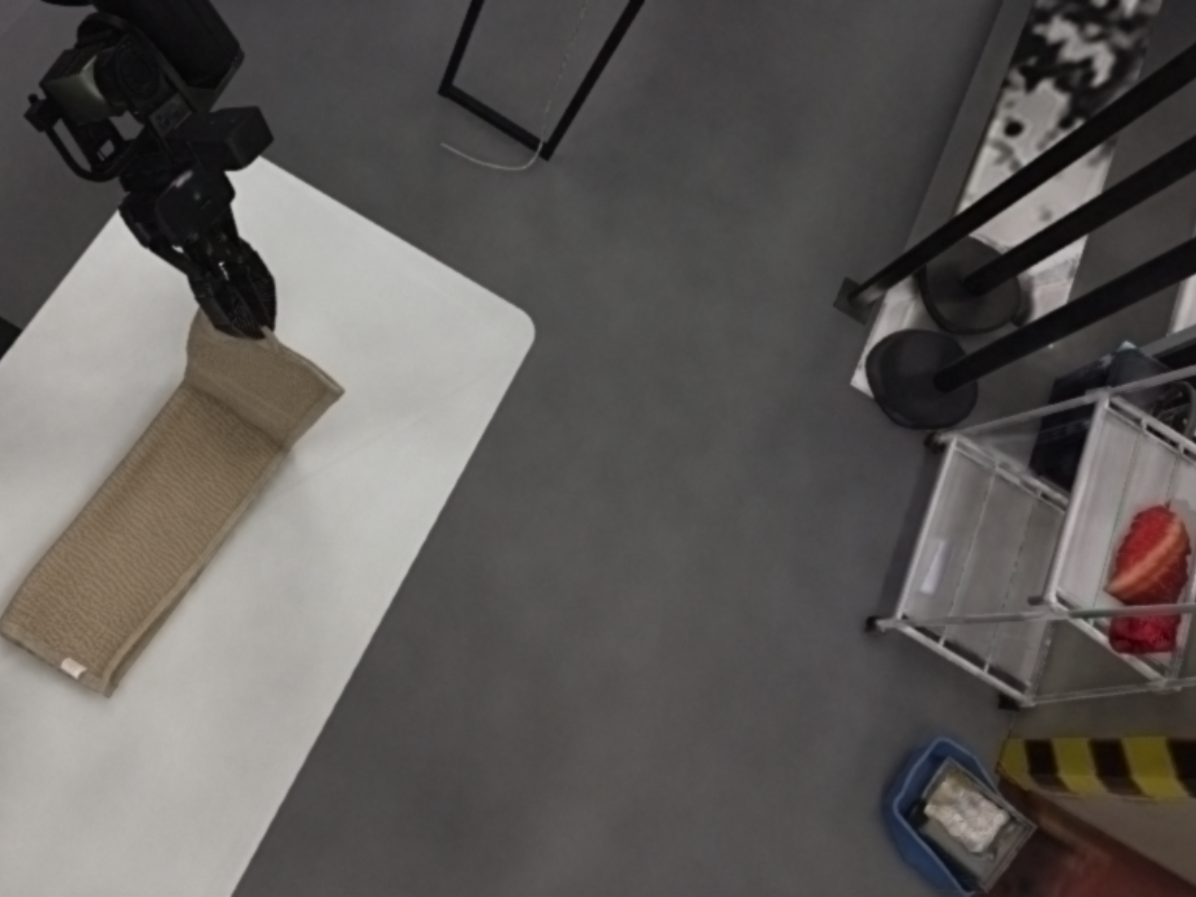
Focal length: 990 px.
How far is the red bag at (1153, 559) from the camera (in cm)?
187.3
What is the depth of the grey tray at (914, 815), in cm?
224.8
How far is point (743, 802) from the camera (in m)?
2.175
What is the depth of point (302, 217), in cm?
144.7
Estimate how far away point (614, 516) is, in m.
2.296
